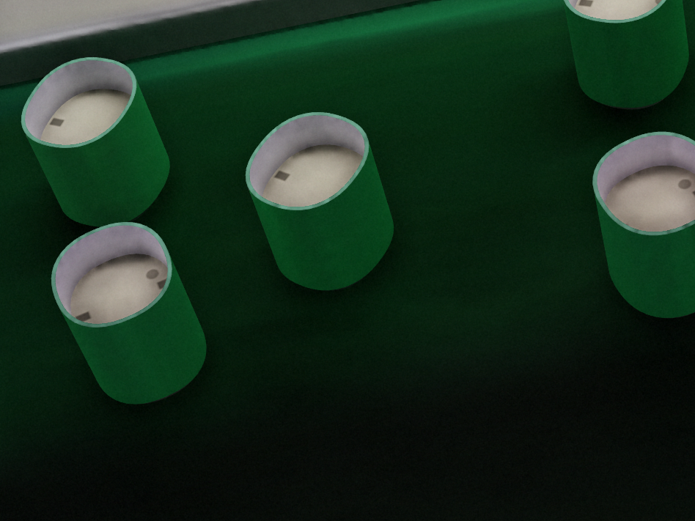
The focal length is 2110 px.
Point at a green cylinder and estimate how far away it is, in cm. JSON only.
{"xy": [671, 266], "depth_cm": 48.1}
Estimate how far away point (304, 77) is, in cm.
57.5
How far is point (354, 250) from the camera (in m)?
0.511
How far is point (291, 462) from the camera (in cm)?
49.3
